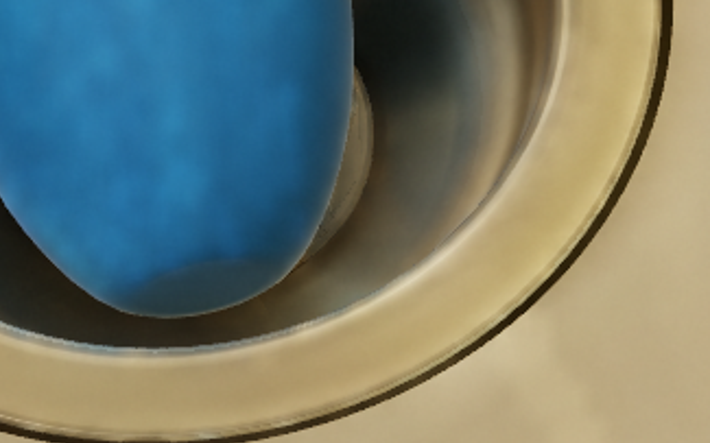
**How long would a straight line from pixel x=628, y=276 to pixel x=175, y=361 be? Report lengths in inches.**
2.0 in

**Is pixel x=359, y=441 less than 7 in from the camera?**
No

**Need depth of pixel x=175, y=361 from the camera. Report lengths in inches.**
14.9 in

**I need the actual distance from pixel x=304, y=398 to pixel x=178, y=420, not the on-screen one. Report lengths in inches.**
0.5 in

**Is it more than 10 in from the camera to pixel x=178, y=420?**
Yes

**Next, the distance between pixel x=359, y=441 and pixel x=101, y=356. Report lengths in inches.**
1.2 in

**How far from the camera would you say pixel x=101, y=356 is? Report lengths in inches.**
14.9 in

